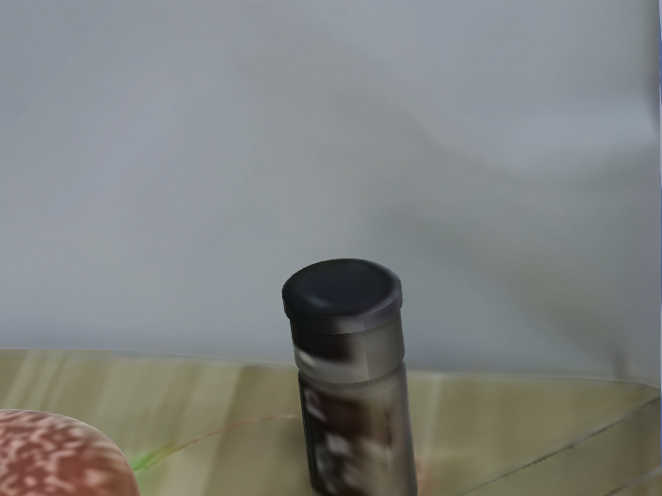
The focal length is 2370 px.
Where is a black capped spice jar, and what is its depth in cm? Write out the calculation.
Pixel: (349, 459)
Edge pixels: (306, 449), (412, 438)
Span in the image = √((412 − 306)² + (449 − 438)²) = 107 px
True span ≈ 4.3 cm
Distance from the camera = focal length × true span ÷ span in the image = 2370 × 4.3 ÷ 107 = 95.2 cm
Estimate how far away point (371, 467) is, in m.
0.930
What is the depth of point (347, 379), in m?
0.909
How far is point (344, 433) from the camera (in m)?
0.922
